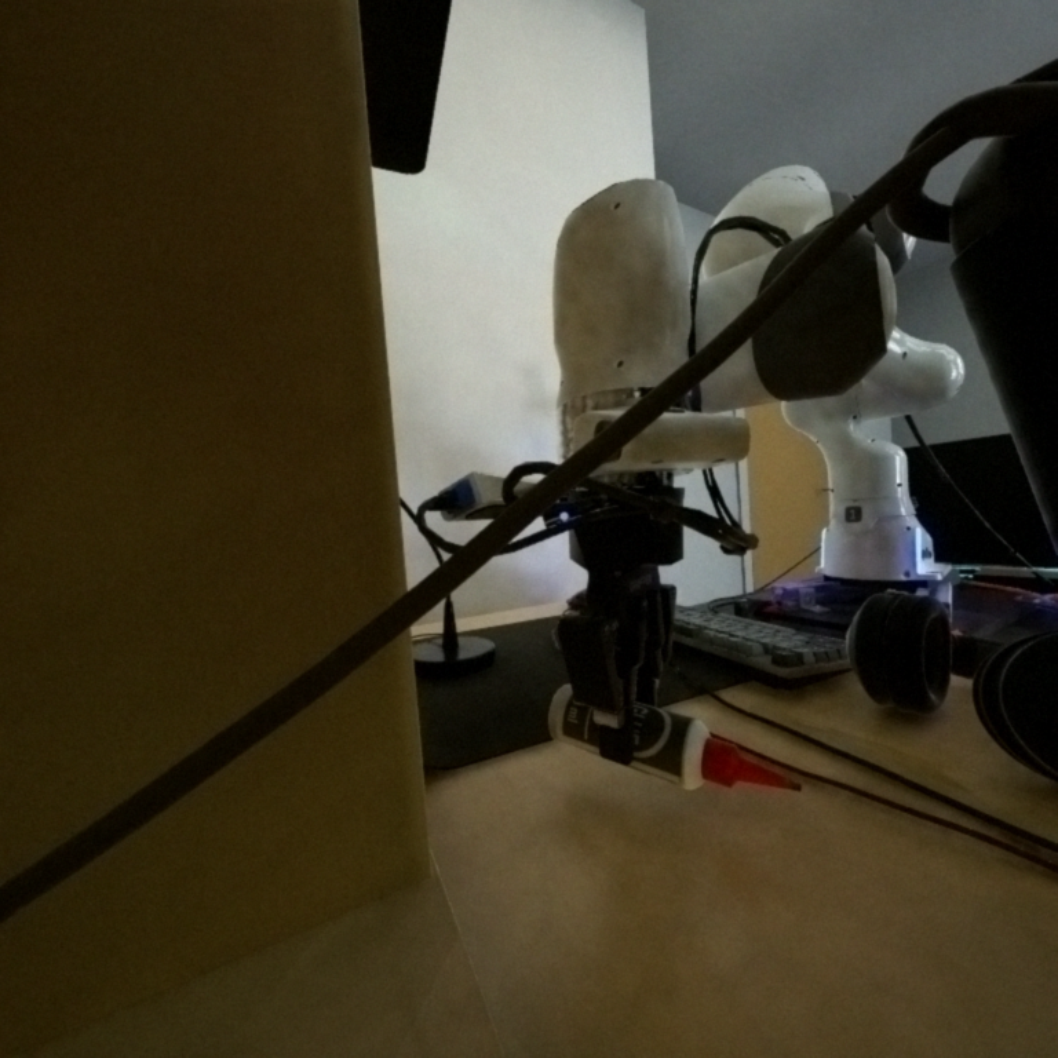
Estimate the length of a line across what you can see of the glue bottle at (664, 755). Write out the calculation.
Physical size ≈ 4.0 cm
Edge pixels: (658, 779), (676, 713)
Size in the image = √((676 − 658)² + (779 − 713)²) = 68 px
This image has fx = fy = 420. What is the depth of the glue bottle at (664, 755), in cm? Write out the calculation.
Distance = focal length × physical size ÷ size in the image = 420 × 4.0 ÷ 68 = 24.7 cm
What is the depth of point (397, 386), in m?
1.131
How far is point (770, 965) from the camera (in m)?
0.173
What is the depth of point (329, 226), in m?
0.190
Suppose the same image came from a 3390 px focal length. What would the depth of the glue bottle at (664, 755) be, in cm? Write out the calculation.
Distance = focal length × physical size ÷ size in the image = 3390 × 4.0 ÷ 68 = 199.4 cm
